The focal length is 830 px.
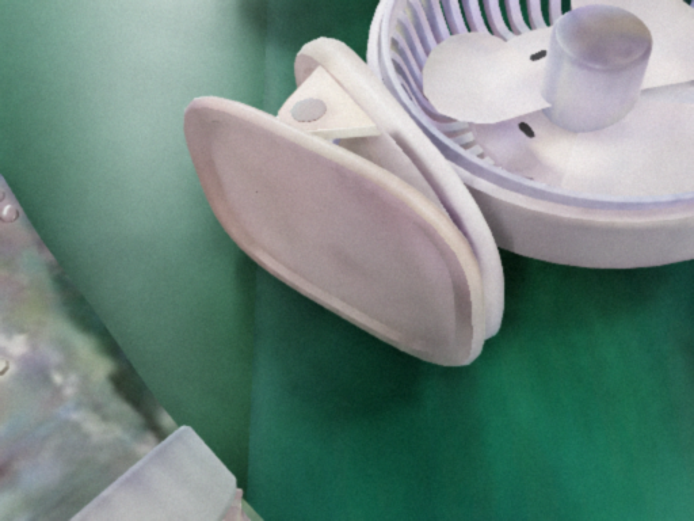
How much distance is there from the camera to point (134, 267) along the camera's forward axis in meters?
0.298

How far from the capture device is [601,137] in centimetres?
28.7

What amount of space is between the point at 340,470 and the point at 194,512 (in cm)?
16.8

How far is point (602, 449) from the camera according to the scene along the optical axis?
0.822 feet

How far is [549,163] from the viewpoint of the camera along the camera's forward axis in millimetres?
286

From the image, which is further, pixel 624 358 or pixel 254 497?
pixel 624 358

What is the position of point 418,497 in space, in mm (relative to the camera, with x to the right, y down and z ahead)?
(21, 70, 245)

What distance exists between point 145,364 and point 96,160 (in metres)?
0.099

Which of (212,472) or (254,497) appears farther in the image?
(254,497)

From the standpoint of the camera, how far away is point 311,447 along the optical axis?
0.839ft

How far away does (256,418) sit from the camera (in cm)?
26.2

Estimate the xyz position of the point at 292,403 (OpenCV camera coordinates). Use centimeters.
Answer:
(-1.8, 4.6, 26.5)

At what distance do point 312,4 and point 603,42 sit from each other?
158 mm

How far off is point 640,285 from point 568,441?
0.066m

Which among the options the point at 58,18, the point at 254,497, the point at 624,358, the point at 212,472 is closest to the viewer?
the point at 212,472

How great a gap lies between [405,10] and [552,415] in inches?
6.10

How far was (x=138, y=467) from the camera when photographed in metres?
0.086

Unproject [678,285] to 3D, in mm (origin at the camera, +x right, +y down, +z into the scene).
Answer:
(114, 9, 284)

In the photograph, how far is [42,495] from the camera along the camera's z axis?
8.50 inches

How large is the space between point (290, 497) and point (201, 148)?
0.112 metres

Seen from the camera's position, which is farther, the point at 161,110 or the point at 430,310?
the point at 161,110

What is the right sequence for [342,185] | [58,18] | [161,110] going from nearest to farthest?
[342,185] < [161,110] < [58,18]

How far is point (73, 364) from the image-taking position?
0.834ft
